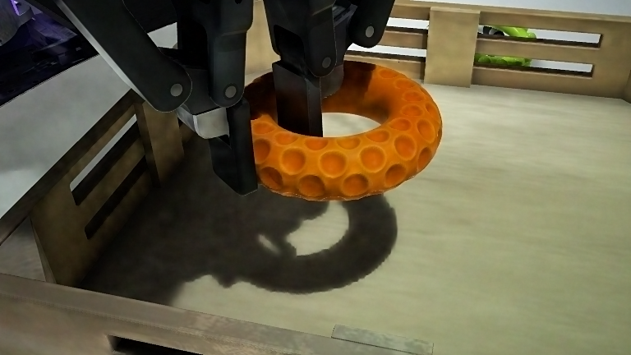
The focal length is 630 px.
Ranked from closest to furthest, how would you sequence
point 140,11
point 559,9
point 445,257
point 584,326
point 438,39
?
point 584,326, point 445,257, point 438,39, point 559,9, point 140,11

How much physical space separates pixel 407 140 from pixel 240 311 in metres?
0.104

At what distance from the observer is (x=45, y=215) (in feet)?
0.825

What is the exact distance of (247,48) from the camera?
0.426 metres

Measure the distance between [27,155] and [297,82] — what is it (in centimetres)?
21.9

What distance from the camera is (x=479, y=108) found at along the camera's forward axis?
39.2 cm

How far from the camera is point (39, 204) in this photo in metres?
0.247

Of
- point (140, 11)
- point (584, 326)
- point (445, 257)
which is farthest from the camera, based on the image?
point (140, 11)

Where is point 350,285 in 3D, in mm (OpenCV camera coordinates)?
(15, 48, 276)

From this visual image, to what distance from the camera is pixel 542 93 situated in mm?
405

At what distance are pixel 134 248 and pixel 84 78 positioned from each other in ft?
0.644

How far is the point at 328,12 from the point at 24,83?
51.8 cm

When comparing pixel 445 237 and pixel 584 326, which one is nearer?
pixel 584 326

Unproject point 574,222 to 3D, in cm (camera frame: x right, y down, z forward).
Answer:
(12.6, 2.2, 30.5)

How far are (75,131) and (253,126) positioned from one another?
202 mm

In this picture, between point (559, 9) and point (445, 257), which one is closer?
point (445, 257)

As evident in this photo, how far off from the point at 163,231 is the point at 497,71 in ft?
0.776

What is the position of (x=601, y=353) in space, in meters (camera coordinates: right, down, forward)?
(0.111, 0.069, 0.244)

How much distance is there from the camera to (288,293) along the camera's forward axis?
27.3cm

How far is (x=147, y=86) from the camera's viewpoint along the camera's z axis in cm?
18.1

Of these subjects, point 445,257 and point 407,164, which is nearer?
point 407,164

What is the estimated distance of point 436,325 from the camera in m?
0.257

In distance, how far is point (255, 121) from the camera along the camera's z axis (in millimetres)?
235
